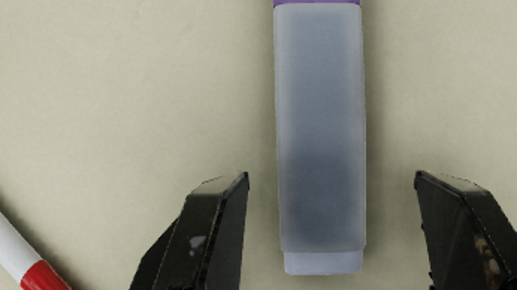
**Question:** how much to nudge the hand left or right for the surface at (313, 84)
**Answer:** Left: 0.2 inches

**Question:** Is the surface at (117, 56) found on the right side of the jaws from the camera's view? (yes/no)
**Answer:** No

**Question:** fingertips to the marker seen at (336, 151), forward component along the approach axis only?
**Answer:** 0.3 inches

